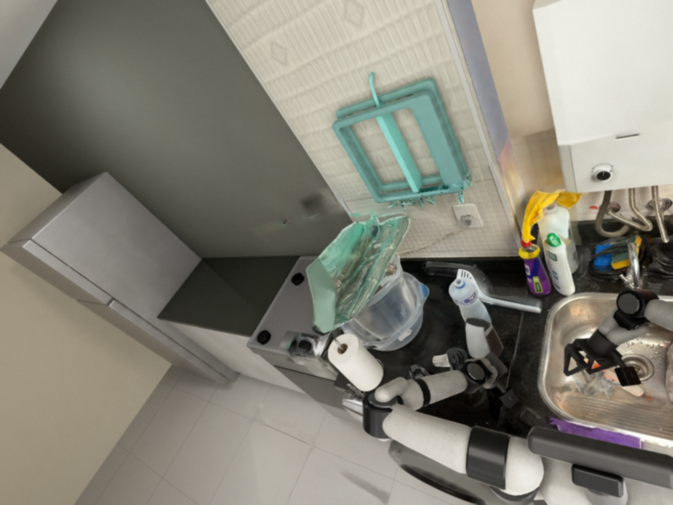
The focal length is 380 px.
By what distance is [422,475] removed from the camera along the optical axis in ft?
5.440

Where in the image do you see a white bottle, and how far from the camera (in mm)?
(564, 275), 1229 mm

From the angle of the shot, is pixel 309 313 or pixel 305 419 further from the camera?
pixel 305 419

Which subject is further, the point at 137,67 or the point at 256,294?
the point at 256,294

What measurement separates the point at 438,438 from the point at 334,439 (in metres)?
1.952

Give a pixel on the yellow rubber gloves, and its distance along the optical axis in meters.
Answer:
[530,217], 1.189 meters

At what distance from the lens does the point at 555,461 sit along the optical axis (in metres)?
0.665

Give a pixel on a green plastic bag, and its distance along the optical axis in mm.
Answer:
[340,300], 1241 mm

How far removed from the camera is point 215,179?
2043 mm

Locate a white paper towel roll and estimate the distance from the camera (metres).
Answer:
(367, 368), 1.347 metres

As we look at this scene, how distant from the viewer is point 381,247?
4.412 ft

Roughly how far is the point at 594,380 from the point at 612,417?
0.156 meters

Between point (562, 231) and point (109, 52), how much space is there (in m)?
1.926

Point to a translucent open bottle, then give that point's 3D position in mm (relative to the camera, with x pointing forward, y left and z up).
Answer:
(460, 294), at (1219, -402, -135)

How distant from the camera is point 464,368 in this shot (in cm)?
93.6

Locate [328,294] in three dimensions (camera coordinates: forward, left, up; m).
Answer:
(1.192, 0.026, -0.134)

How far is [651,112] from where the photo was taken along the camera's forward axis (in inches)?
34.34

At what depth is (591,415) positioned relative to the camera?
43.05 inches

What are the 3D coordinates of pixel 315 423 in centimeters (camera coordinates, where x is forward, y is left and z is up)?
(257.2, 14.6, -116.8)

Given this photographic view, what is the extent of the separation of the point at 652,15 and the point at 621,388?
105.9 cm

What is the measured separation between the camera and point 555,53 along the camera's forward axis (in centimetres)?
86.3

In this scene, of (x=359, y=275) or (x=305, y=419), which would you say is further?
(x=305, y=419)

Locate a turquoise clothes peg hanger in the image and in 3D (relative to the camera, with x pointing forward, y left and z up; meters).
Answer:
[443, 157], at (1.096, -0.311, 0.277)
